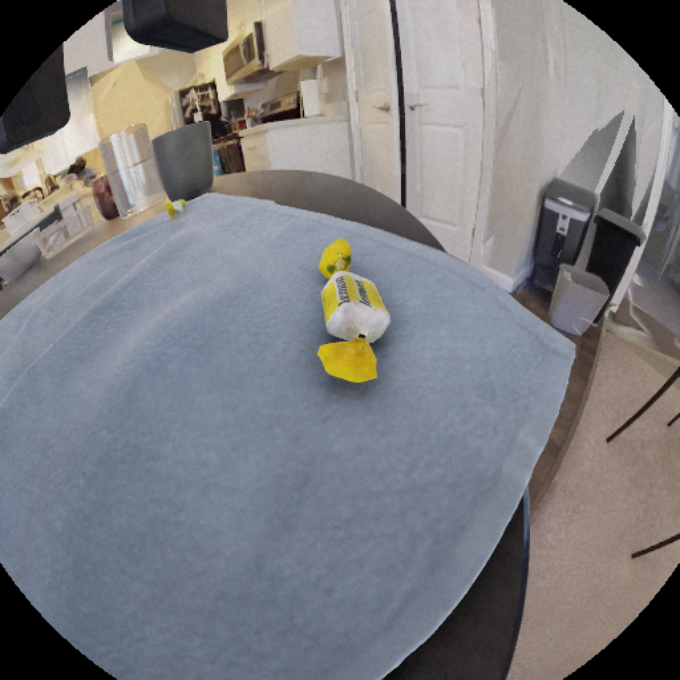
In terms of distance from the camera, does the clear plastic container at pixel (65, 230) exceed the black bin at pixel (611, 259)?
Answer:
nope
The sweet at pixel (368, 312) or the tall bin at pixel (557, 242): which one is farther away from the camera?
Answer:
The tall bin is deeper.
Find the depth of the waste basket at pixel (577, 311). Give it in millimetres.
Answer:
Roughly 952 mm from the viewpoint.
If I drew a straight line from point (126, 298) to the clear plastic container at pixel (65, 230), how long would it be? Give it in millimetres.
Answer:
About 504 mm.
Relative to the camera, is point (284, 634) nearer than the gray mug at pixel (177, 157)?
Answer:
yep
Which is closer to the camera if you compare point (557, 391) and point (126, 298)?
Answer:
Point (557, 391), I think.
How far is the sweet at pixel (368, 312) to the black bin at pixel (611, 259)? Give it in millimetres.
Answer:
Roughly 1572 mm.
